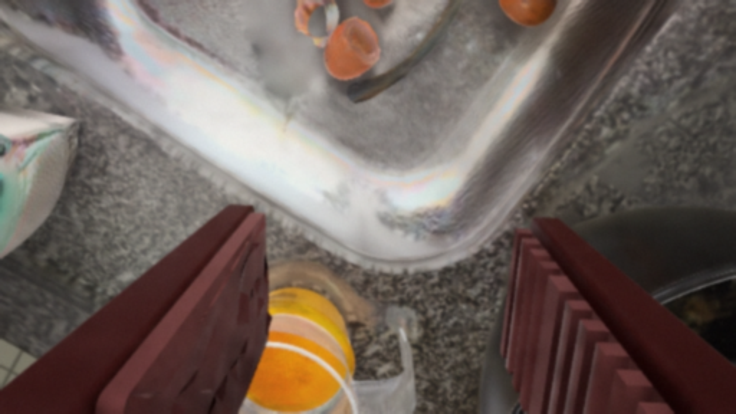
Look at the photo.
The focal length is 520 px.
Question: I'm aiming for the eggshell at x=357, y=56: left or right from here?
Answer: left

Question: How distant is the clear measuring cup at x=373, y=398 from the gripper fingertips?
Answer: 234 millimeters

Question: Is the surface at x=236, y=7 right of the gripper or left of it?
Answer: left

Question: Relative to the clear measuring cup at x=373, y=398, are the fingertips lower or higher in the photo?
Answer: higher

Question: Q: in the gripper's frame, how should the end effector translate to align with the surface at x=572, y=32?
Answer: 142 millimeters right, 46 millimeters up

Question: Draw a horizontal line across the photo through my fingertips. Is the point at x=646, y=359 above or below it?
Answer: below

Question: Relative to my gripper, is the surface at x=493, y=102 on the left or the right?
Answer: right

